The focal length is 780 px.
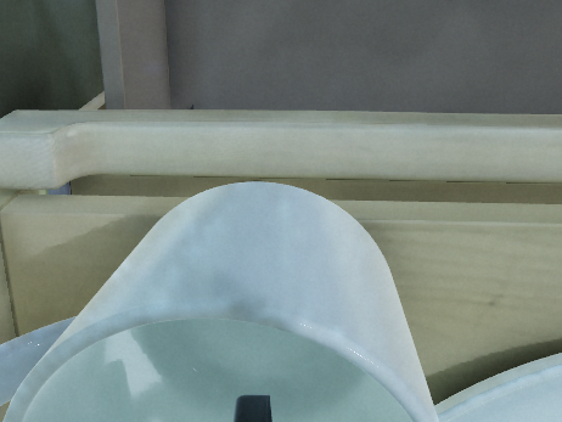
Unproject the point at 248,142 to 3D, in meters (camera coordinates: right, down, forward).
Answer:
(-0.011, -0.022, 0.267)

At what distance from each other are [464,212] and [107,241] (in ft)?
0.363

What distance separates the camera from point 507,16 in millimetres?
383

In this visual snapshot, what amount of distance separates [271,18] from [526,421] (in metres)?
0.229

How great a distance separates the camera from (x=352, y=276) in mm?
171

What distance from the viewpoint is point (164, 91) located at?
39.2cm

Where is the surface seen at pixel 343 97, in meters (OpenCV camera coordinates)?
(0.031, -0.055, 0.400)

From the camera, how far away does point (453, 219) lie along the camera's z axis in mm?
237

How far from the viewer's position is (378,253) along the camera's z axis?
0.215 metres

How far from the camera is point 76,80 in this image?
67.7 centimetres

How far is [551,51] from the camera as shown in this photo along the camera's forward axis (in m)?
0.388

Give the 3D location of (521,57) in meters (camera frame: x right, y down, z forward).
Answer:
(0.114, -0.072, 0.389)

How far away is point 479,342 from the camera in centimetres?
24.8

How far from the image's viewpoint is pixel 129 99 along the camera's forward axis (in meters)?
0.321
